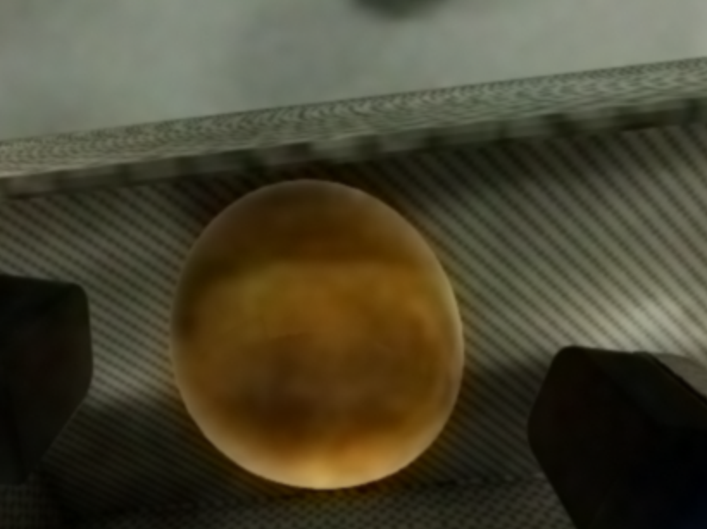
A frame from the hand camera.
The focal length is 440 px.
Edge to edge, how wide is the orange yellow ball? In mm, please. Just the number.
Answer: 41
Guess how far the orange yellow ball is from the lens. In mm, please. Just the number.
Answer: 52
